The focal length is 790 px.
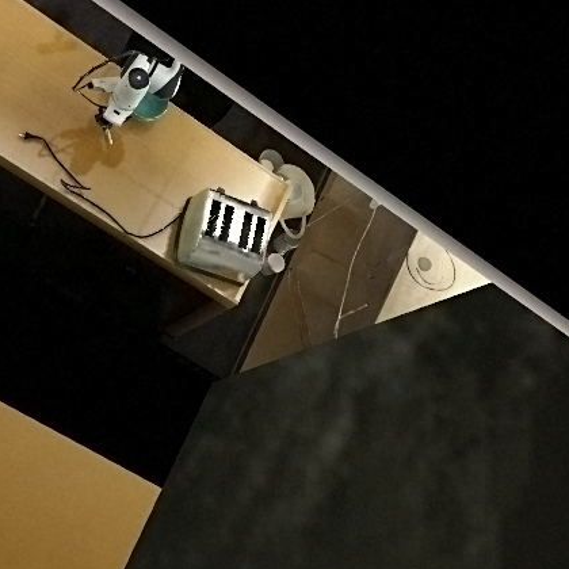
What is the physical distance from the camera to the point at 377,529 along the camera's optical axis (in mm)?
1864

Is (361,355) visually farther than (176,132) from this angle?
No

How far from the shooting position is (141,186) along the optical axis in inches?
108.71

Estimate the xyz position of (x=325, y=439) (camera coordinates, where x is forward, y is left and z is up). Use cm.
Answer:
(232.8, -11.9, -44.7)

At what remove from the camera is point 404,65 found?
1.061 meters

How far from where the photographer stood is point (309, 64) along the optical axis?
3.229 ft

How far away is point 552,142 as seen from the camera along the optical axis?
45.73 inches

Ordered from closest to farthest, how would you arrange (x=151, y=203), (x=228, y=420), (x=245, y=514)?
(x=245, y=514) → (x=151, y=203) → (x=228, y=420)

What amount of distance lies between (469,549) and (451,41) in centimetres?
97.1

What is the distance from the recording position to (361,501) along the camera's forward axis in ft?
6.514

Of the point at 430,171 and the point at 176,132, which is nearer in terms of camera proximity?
the point at 430,171

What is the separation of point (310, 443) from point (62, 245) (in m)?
1.579

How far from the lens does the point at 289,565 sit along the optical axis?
211.7 centimetres

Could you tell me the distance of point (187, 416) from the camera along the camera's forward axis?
137.27 inches

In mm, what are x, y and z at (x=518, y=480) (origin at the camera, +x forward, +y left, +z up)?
(1548, -447, -373)

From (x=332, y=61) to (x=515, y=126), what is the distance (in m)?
0.306

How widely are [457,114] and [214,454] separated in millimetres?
2205
